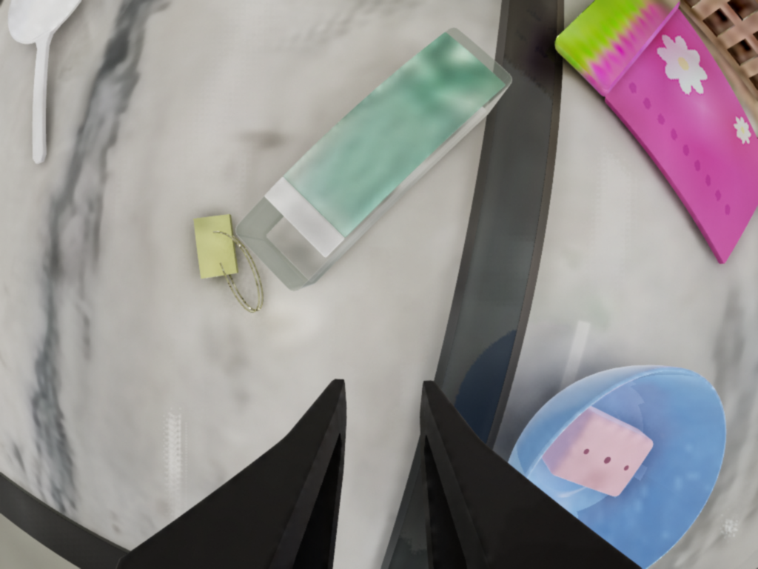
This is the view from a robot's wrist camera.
The alignment correction needed for the white round utensil in the gripper's frame is 12 inches to the left and 7 inches up.
To line the gripper up with the flat magenta pack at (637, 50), it needs to move 7 inches to the right.
In this image, the clear rectangular container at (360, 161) sits on the gripper's left.
